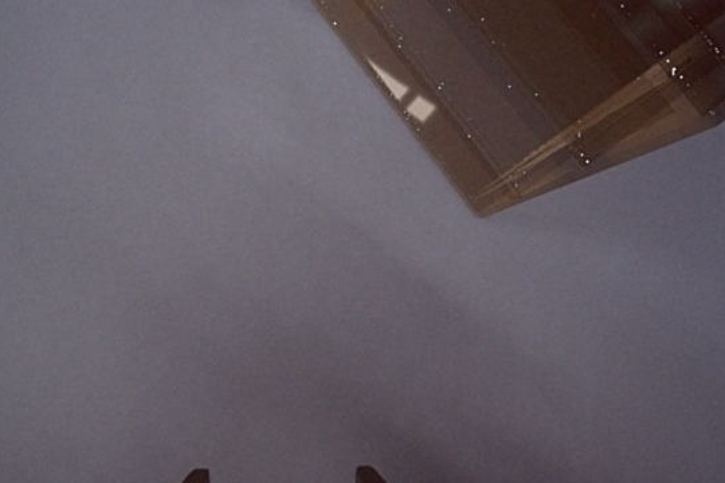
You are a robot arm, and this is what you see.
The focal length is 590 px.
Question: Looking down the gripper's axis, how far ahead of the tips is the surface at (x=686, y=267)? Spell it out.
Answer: nine centimetres

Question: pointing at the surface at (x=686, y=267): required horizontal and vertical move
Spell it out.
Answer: fourteen centimetres right and zero centimetres up

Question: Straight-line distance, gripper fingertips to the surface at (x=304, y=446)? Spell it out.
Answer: eight centimetres

